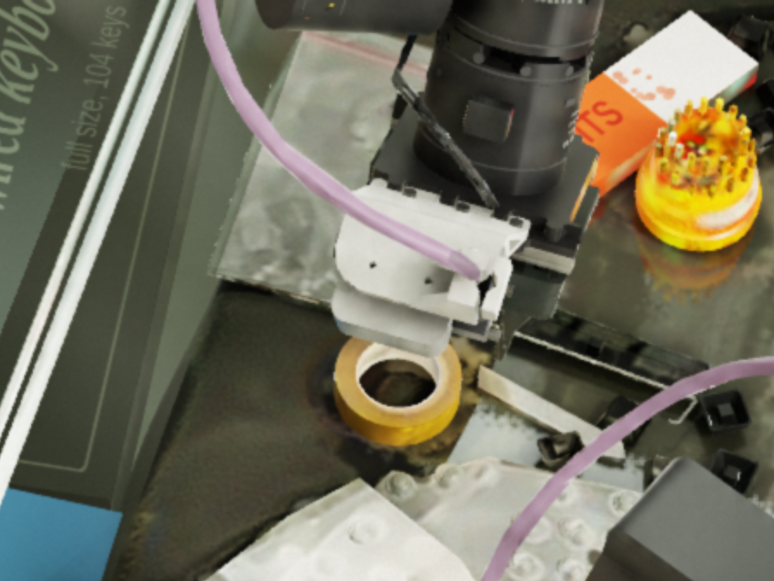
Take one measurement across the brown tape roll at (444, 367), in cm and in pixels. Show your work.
Real span ≈ 5.1 cm
Edge pixels: (333, 389), (459, 396)
Span in the image = √((459 − 333)² + (396 − 389)²) = 126 px
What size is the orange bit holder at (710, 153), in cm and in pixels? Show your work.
Real span ≈ 6.0 cm
Edge pixels: (698, 107), (698, 250)
Span in the image = 250 − 107 = 143 px
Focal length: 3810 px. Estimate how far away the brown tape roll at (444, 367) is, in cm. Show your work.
Distance from the camera = focal length × real span / span in the image = 3810 × 5.1 / 126 = 154.2 cm
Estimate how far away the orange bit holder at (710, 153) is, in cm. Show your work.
Distance from the camera = focal length × real span / span in the image = 3810 × 6.0 / 143 = 159.9 cm
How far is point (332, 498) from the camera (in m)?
1.502
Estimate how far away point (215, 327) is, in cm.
156.2
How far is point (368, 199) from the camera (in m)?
1.335
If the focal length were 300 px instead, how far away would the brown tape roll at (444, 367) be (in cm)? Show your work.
Distance from the camera = focal length × real span / span in the image = 300 × 5.1 / 126 = 12.1 cm
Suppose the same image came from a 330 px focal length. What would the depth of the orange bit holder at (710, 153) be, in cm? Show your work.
Distance from the camera = focal length × real span / span in the image = 330 × 6.0 / 143 = 13.8 cm
